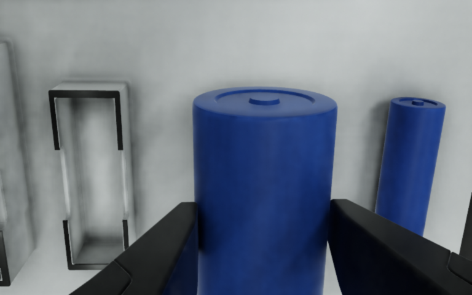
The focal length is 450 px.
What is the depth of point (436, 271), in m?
0.071
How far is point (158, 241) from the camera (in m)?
0.083
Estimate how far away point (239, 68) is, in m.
0.132
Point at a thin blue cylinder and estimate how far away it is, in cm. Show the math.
Pixel: (410, 120)
Edges: (382, 160), (434, 169)
Apparent size = sqrt((434 - 382)^2 + (169 - 160)^2) = 53 px
Actual size: about 1.5 cm
Depth = focal length * actual size / apparent size = 450 * 1.5 / 53 = 12.7 cm
